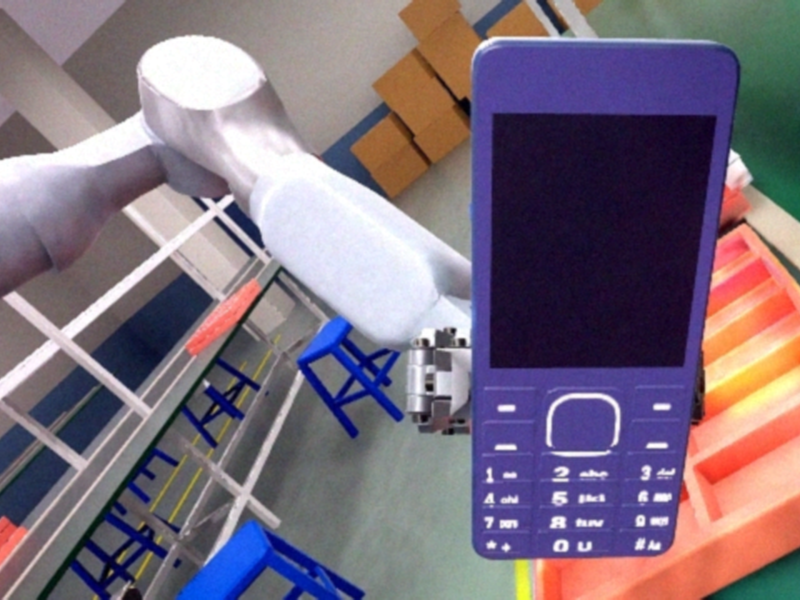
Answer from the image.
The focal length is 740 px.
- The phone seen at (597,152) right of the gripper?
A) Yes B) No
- A) Yes
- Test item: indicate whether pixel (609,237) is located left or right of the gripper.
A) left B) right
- B) right
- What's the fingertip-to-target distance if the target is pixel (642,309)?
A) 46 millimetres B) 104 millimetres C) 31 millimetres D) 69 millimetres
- D) 69 millimetres
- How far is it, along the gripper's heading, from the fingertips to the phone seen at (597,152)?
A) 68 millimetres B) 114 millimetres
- A) 68 millimetres
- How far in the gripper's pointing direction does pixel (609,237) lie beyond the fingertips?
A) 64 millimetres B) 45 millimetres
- A) 64 millimetres
